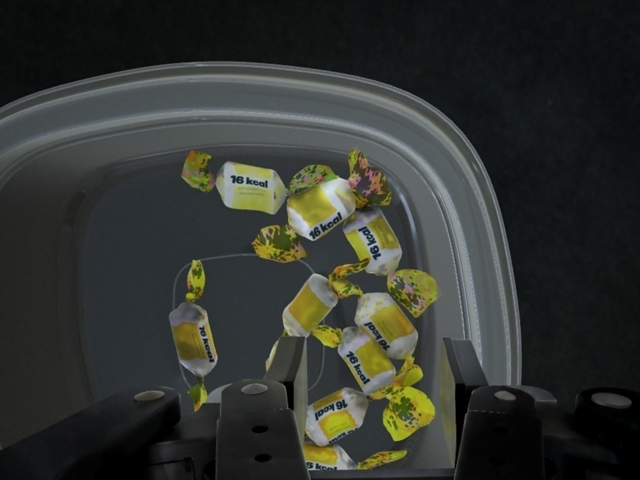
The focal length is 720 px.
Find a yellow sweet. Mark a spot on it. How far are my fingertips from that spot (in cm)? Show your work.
Where the fingertips would meet: pixel (374, 371), depth ~ 18.5 cm
Yellow sweet: pixel (198, 331), depth ~ 25.4 cm
Forward = object depth - fingertip depth = 25.4 - 18.5 = 6.9 cm
Right of the fingertips ~ -6.1 cm
Down from the fingertips ~ -0.4 cm
Total distance = sqrt(forward**2 + right**2 + down**2) = sqrt(6.9**2 + (-6.1)**2 + (-0.4)**2) = 9.2 cm
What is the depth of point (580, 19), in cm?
24.6
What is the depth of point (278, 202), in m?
0.25
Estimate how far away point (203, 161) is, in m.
0.24
